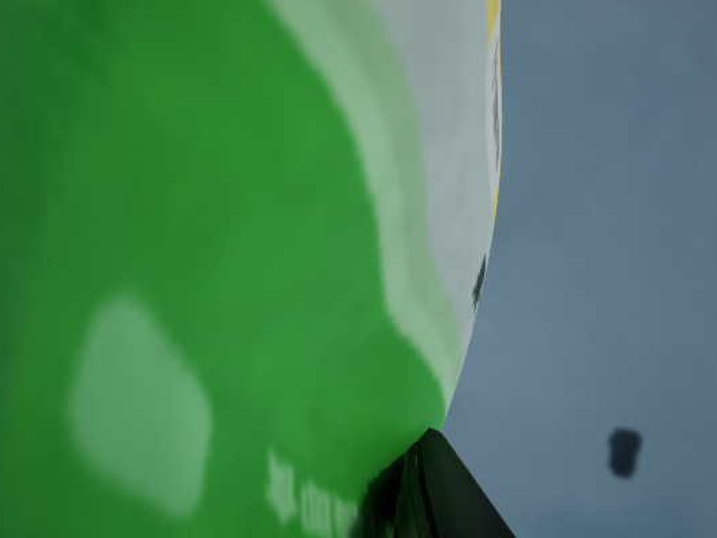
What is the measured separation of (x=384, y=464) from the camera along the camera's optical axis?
8.5 cm

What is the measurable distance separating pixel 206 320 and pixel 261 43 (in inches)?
0.61

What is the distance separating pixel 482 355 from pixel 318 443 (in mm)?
213

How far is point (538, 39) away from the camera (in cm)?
33.9

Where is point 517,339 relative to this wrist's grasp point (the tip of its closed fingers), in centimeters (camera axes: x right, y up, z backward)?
(5.8, 0.1, -17.8)

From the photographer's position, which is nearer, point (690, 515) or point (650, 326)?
point (690, 515)

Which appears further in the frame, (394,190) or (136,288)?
(394,190)

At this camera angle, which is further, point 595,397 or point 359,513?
point 595,397

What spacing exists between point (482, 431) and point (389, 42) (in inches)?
8.98

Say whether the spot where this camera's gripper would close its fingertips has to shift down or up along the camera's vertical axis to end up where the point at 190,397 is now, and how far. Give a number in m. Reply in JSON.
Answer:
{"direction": "up", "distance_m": 0.020}

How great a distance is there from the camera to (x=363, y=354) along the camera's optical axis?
0.244 feet

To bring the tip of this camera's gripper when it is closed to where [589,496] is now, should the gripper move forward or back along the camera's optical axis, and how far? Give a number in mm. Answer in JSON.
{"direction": "forward", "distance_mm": 155}

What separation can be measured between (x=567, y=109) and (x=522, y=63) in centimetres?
3.1

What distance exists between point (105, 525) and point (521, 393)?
0.251m

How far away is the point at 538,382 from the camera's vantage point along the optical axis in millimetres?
270

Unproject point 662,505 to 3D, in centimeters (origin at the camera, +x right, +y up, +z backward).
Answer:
(10.1, -7.8, -25.1)

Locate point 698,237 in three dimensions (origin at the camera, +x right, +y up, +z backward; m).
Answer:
(0.131, 0.012, -0.290)

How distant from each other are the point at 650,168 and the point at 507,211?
0.200ft

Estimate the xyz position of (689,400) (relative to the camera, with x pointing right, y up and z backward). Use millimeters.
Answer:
(114, -45, -261)

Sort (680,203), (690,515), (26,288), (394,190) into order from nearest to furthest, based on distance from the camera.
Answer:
(26,288), (394,190), (690,515), (680,203)

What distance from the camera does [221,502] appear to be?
0.044 meters

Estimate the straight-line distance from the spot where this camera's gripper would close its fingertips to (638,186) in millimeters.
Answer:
241

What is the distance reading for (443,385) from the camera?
0.320 feet

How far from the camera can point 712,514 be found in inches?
9.74

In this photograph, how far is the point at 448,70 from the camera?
6.6 centimetres

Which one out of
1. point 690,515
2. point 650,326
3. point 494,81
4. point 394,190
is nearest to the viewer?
point 394,190

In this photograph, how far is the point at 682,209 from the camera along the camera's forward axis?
0.973 feet
